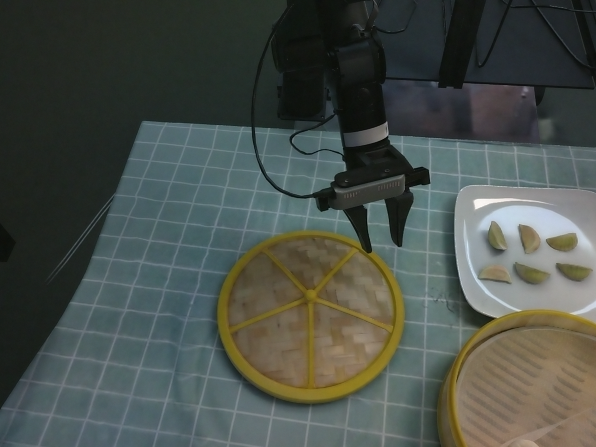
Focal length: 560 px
Estimate the distance between the camera and the bamboo steamer basket located at (447, 422). (Unit: centimeters) -> approx. 65.1 cm
Report the depth value at the bamboo steamer lid located at (306, 351). (Unit: centimeters) -> approx. 72.8 cm
What's the camera's distance to the peach dumpling located at (495, 274), in centimeters? -> approx. 79.9 cm
distance from camera to the green dumpling located at (533, 277), in centimeters? -> approx. 78.8 cm
Depth to the point at (98, 436), please. (Unit: centimeters) -> approx. 69.9 cm
How far away from the viewer does the point at (11, 397) sit, in centimeters? -> approx. 73.1 cm
Let me know the depth of the point at (298, 17). (Unit: centimeters) -> approx. 83.7 cm
